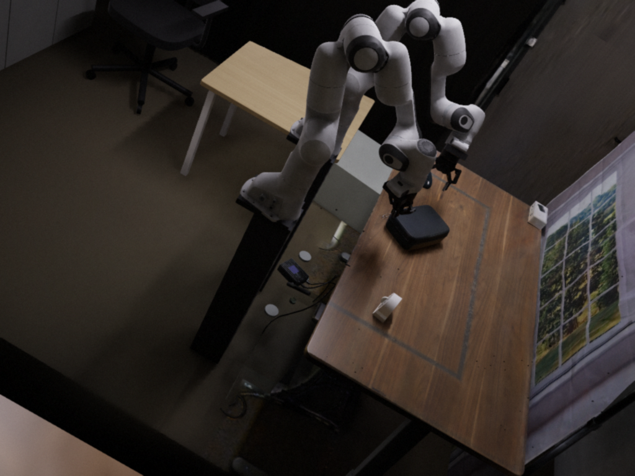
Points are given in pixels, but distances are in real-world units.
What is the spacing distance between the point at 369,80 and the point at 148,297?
1.36 metres

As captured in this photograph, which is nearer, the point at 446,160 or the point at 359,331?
the point at 359,331

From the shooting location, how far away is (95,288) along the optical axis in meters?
2.71

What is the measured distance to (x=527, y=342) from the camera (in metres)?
2.25

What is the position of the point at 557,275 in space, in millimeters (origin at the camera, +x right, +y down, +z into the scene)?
(936, 146, 2424)

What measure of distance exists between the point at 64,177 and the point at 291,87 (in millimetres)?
1243

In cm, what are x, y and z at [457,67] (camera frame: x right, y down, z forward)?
(49.4, -60.2, 219.9)

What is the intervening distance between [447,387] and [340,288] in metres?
0.46

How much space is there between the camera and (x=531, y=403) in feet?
6.67

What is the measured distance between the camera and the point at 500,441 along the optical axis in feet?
6.17

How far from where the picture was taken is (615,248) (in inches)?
84.48

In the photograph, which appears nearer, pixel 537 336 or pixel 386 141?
pixel 386 141

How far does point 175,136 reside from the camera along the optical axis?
11.953ft

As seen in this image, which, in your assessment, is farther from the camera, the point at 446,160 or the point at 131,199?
the point at 131,199

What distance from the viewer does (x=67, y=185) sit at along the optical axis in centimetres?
304.6

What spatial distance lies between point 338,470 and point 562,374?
1.07m

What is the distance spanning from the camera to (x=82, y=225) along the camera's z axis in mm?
2918
